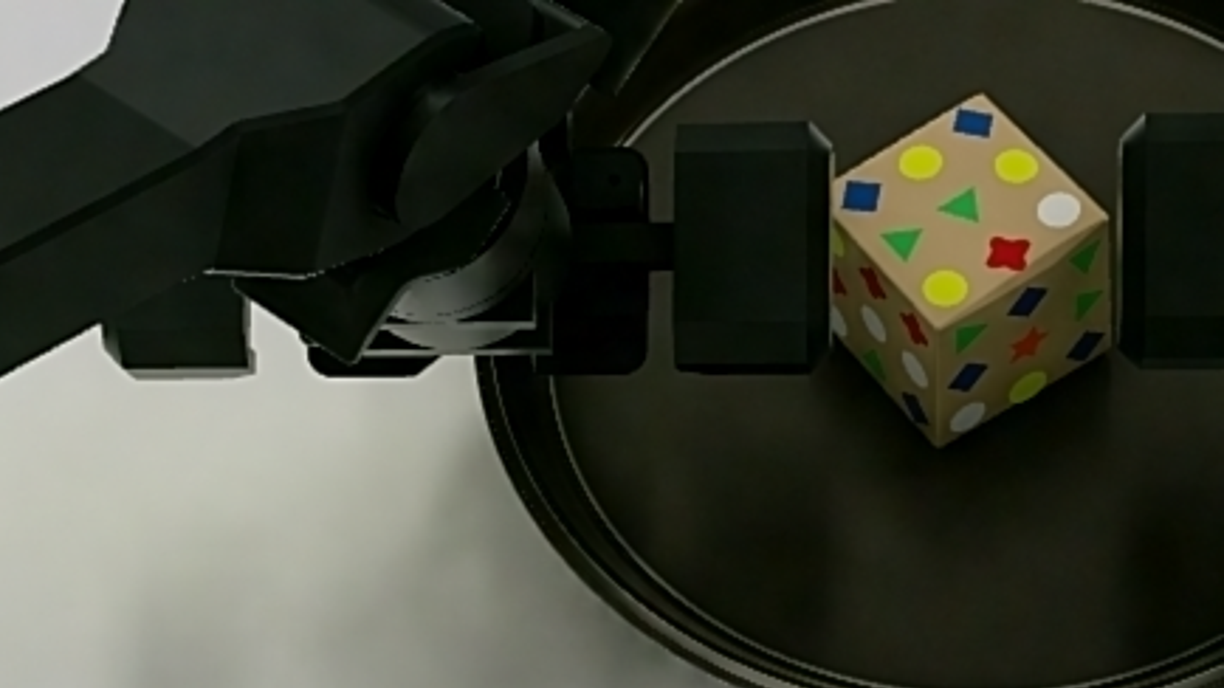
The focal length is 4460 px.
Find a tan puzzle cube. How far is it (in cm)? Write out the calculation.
Pixel: (940, 317)
Endpoints: (890, 146), (1042, 388)
Apparent size = sqrt((1042 - 890)^2 + (388 - 146)^2) = 286 px
Physical size ≈ 7.7 cm
Depth = focal length * physical size / apparent size = 4460 * 7.7 / 286 = 120.1 cm
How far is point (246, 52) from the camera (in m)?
0.950
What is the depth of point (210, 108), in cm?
93.8
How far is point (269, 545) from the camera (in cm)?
124.7
